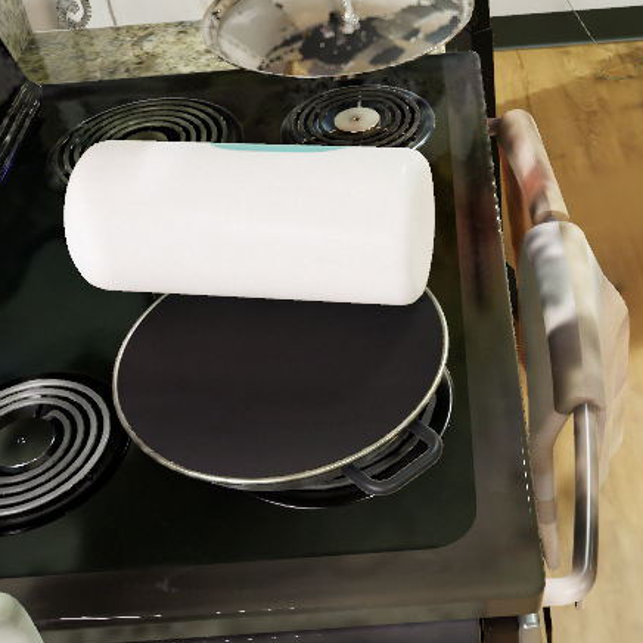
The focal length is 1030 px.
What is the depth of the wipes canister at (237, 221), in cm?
79.8
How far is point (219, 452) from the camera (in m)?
0.727
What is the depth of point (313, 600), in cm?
69.1
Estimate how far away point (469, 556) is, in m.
0.715
